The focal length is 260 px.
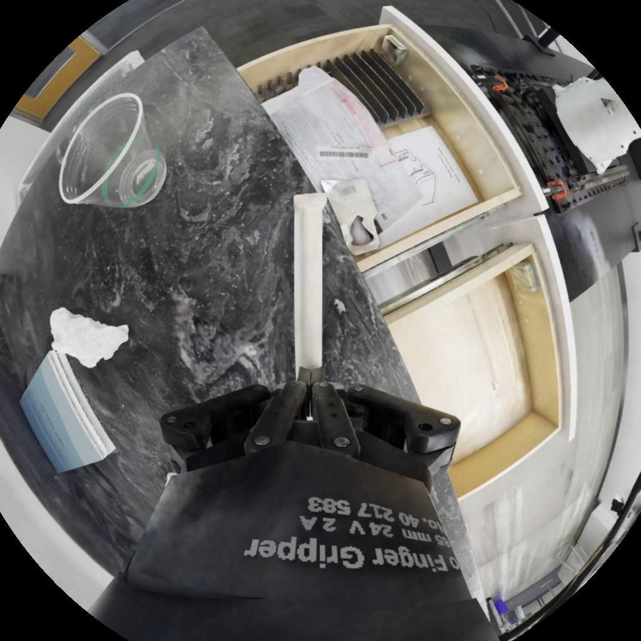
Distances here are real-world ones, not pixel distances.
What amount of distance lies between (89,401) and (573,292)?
2.519 feet

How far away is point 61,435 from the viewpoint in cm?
21.0

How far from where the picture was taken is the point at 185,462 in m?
0.067

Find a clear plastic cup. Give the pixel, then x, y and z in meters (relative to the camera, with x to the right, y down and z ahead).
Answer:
[102, 144], at (-0.197, -0.159, 0.132)

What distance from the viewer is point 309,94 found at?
255 mm

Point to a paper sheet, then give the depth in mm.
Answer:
(439, 179), 316 mm

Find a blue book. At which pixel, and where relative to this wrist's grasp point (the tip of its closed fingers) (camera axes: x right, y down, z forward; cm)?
(46, 414), offset (-40.6, 10.0, 2.9)

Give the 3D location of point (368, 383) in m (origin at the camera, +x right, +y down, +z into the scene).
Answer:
(0.040, 0.053, 0.209)

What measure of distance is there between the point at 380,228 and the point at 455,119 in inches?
8.55

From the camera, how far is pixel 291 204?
188 mm

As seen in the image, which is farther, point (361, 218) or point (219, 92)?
point (361, 218)

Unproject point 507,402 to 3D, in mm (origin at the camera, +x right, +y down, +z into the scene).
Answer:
(345, 151, 372)

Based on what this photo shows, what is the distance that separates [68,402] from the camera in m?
0.197

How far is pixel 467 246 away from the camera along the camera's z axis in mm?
1008

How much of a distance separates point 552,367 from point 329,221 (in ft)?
1.330

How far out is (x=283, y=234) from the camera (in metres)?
0.192

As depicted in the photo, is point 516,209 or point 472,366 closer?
point 516,209

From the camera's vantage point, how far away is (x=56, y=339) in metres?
0.156

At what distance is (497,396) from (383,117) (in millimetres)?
494

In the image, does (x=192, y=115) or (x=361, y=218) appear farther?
(x=361, y=218)
